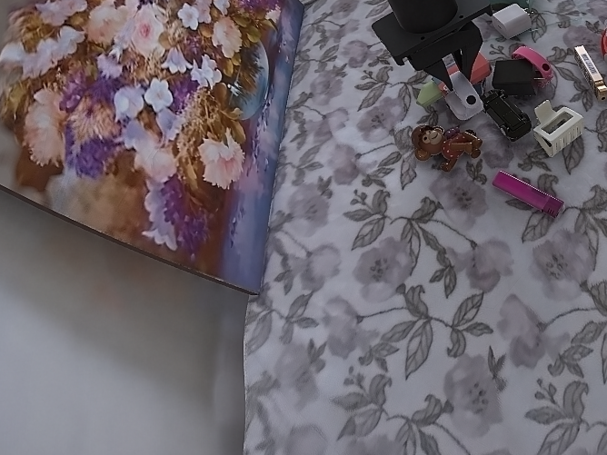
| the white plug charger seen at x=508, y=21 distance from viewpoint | 44 cm |
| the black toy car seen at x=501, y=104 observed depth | 40 cm |
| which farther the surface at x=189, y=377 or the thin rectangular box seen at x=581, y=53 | the surface at x=189, y=377 |
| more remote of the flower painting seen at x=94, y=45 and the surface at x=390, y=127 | the surface at x=390, y=127 |
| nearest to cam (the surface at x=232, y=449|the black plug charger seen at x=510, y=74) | the black plug charger seen at x=510, y=74 |
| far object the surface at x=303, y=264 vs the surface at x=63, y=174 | the surface at x=303, y=264 |
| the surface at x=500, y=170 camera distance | 41 cm |
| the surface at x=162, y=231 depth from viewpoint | 42 cm |
